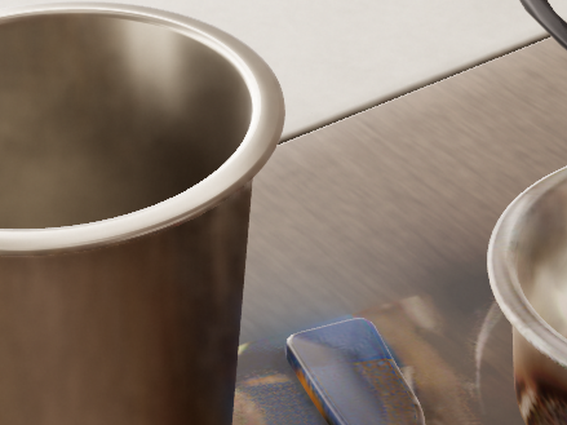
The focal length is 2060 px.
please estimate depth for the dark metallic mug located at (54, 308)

603 millimeters

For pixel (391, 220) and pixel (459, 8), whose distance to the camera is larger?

Pixel (459, 8)

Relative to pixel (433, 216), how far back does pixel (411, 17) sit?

138 millimeters

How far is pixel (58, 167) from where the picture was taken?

714 millimeters

